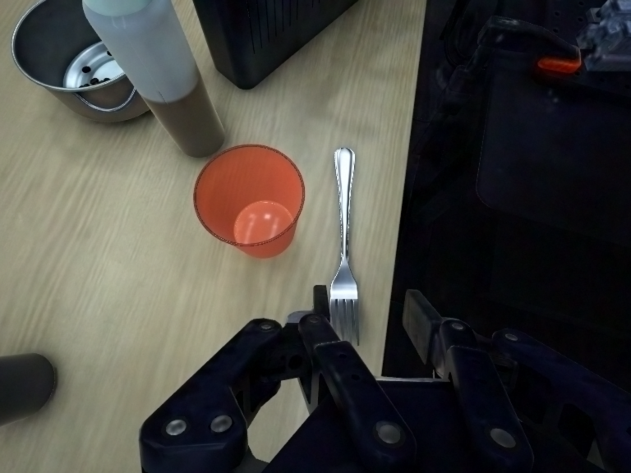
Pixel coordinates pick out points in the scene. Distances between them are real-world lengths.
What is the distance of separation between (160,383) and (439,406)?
0.773 feet

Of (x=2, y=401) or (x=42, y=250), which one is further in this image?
(x=42, y=250)

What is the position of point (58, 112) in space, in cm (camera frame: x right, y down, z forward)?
(-26.2, -12.6, 30.8)

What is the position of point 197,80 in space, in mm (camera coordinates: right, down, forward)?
(-89, -118, 227)

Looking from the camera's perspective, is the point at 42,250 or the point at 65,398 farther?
the point at 42,250

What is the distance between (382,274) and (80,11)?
391 millimetres

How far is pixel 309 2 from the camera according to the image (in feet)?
0.98

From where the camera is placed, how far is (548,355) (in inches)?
4.11

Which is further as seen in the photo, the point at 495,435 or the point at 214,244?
the point at 214,244

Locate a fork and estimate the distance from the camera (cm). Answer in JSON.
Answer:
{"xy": [343, 168], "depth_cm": 29.9}

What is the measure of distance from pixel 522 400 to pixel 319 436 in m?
0.09

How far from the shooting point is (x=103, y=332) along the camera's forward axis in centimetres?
25.1

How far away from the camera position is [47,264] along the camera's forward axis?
26.5cm

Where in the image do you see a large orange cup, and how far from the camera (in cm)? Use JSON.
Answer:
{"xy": [252, 202], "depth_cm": 28.7}

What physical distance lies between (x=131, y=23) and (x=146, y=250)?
0.575ft

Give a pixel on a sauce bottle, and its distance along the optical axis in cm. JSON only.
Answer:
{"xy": [162, 58], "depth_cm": 19.0}

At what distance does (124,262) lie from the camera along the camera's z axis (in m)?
0.27

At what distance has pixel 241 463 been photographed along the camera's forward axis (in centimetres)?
7.0

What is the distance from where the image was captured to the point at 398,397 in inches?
3.35

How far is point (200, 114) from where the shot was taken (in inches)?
9.79
